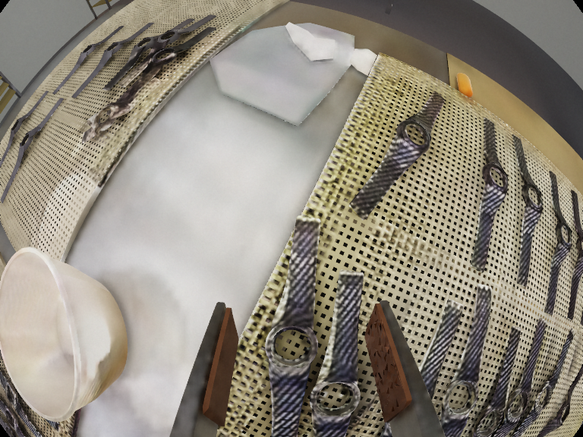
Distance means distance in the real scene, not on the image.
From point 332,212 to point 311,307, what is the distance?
0.079 meters

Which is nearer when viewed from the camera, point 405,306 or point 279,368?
point 279,368

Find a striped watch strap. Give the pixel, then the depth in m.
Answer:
(342, 340), 0.163 m

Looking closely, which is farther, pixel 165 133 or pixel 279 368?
pixel 165 133

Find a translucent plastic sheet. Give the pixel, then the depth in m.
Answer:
(282, 74), 0.259 m

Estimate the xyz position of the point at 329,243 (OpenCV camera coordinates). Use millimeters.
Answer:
(29, 20, 190)

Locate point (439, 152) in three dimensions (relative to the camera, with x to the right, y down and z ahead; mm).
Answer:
(156, -70, 220)

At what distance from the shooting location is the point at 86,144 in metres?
0.229

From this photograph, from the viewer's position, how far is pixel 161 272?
0.190 meters

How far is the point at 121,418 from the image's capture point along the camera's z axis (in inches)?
5.58

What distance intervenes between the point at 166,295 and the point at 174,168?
12.2 centimetres

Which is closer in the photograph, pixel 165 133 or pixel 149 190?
pixel 149 190

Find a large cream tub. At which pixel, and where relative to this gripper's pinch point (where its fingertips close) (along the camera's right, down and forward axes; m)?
(70, 353), offset (-0.237, 0.093, 0.050)

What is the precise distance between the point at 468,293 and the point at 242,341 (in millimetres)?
206

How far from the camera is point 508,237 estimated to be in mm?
190

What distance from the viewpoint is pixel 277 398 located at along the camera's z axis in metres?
0.145

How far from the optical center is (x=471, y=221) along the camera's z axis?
0.196 meters

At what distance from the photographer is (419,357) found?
0.158 metres

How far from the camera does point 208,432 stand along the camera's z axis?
58 mm

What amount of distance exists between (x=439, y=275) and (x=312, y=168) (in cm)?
14.9
